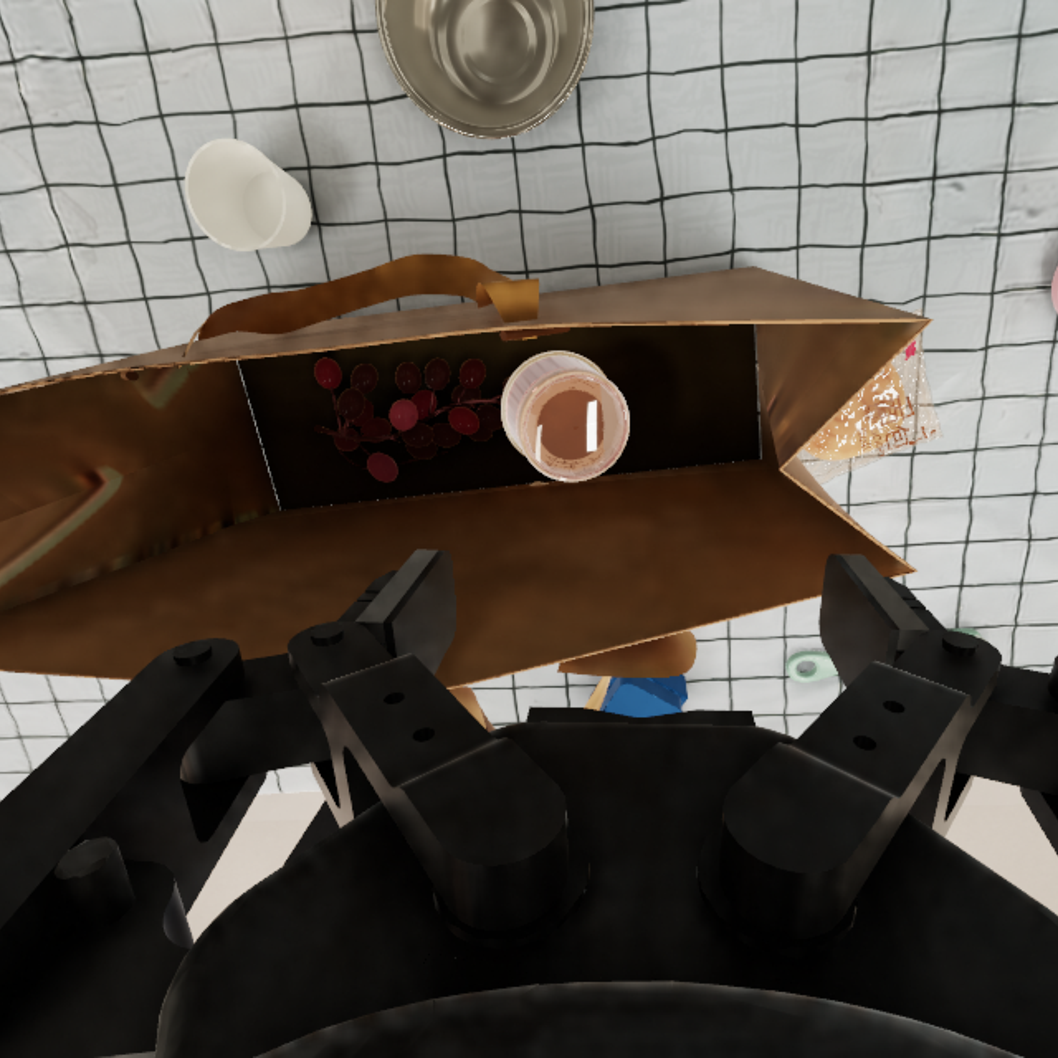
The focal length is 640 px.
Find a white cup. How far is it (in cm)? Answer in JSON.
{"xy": [223, 184], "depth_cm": 42.7}
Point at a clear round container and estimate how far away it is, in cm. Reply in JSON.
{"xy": [549, 361], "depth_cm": 43.6}
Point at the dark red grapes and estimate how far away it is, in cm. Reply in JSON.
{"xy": [357, 414], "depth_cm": 46.1}
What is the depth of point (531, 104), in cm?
42.0
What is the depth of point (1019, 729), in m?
0.096
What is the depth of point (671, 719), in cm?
8.7
